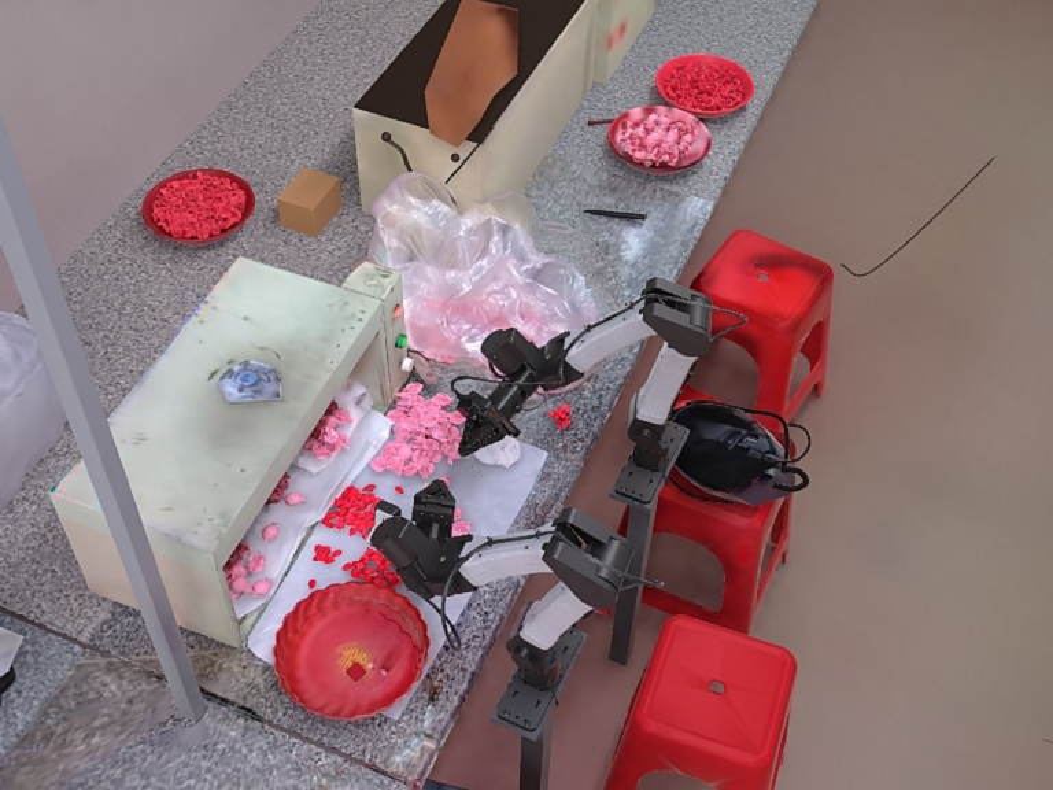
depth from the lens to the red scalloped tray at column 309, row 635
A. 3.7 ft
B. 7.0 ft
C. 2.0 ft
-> B
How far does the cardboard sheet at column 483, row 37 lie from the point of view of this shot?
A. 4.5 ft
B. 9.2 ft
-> B
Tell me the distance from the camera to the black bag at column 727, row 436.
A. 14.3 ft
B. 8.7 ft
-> B
